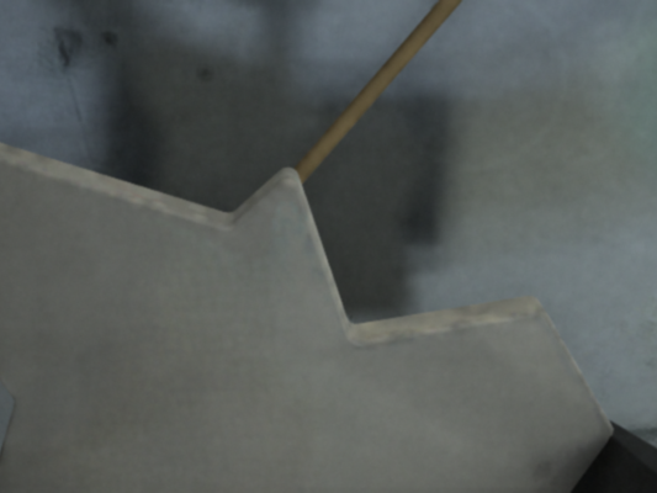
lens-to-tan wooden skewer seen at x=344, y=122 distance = 16 cm.
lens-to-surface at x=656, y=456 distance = 10 cm.
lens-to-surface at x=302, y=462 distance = 10 cm.
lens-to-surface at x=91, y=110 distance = 16 cm.
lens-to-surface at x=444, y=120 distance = 16 cm.
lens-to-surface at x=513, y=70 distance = 16 cm.
